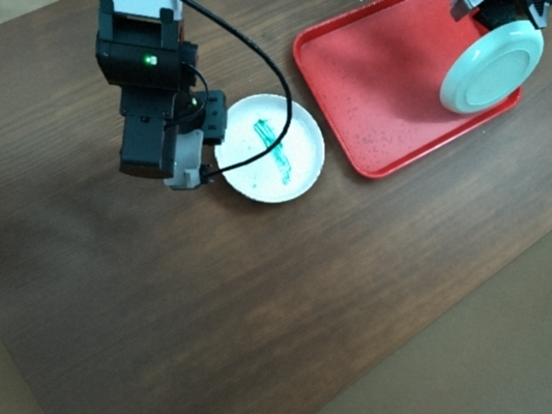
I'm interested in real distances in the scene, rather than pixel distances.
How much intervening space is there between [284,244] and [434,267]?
0.281 meters

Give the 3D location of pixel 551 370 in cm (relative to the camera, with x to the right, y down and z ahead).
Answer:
(31.1, 18.4, 43.6)

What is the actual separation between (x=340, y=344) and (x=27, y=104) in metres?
0.636

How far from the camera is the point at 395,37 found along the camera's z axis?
75.9 cm

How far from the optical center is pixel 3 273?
59.4 cm

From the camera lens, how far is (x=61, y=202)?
62.1cm

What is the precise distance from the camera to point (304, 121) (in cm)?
68.8

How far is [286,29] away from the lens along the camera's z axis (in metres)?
0.726

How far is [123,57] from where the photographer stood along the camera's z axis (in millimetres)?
348

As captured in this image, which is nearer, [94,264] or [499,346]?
[499,346]

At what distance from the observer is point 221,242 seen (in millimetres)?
652

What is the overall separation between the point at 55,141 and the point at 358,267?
0.537m

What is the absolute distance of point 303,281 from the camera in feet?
2.186

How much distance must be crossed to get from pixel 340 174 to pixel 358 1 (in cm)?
34.7

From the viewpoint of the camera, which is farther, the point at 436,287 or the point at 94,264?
the point at 436,287

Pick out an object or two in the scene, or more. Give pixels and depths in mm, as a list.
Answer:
- plate [505, 57]: 636 mm

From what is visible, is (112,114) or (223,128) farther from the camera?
(112,114)

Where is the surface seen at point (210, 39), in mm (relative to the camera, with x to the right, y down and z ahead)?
(-114, -295, 699)
